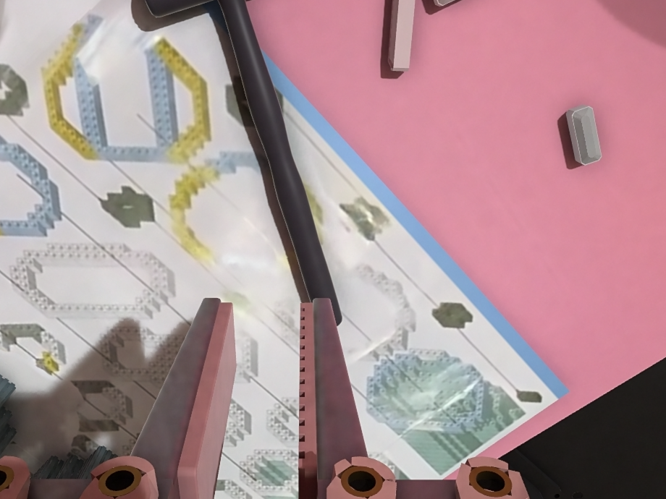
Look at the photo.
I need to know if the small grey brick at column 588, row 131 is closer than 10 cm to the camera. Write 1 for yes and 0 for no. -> 0
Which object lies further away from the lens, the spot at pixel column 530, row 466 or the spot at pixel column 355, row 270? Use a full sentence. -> In this photo, of the spot at pixel column 530, row 466 and the spot at pixel column 355, row 270, the more distant one is the spot at pixel column 530, row 466.
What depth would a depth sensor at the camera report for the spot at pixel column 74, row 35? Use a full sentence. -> The distance between the lens and the spot at pixel column 74, row 35 is 21 cm.
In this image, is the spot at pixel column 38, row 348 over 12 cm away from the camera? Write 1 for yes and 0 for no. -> 1
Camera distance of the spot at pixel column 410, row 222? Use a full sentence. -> In this image, the depth of the spot at pixel column 410, row 222 is roughly 24 cm.
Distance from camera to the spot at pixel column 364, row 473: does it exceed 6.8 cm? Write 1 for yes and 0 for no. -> 1
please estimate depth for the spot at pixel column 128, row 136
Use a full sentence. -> The z-distance from the camera to the spot at pixel column 128, row 136 is 22 cm.
